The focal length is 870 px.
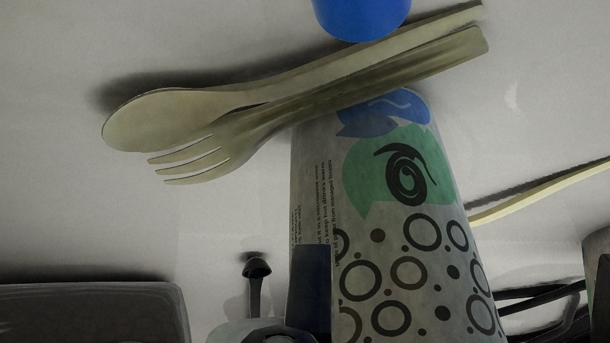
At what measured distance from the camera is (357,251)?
0.990 feet

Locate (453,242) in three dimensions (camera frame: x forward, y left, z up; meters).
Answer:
(0.309, -0.053, -0.025)

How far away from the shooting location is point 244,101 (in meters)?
0.32

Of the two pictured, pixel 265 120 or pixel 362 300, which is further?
pixel 265 120

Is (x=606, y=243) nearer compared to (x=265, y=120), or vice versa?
(x=265, y=120)

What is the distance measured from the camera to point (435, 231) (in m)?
0.31

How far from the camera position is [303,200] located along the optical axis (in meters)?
0.33

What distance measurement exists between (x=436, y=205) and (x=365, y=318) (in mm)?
52

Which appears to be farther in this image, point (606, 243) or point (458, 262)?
point (606, 243)

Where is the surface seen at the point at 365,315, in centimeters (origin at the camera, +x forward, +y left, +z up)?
(29.0, -2.0, -4.8)

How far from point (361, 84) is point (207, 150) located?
0.223ft

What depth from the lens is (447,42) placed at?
303mm

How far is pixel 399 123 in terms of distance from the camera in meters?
0.33

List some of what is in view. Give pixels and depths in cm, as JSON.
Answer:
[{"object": "cream fork", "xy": [236, 135], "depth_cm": 34.2}, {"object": "cream utensil", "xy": [536, 195], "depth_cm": 44.3}, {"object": "black scoop", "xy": [259, 268], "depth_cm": 50.7}]

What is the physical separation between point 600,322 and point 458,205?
163 mm

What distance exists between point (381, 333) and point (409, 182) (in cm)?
5.8

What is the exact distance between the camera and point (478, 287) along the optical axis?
12.04 inches

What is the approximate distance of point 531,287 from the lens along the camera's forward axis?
0.62 metres
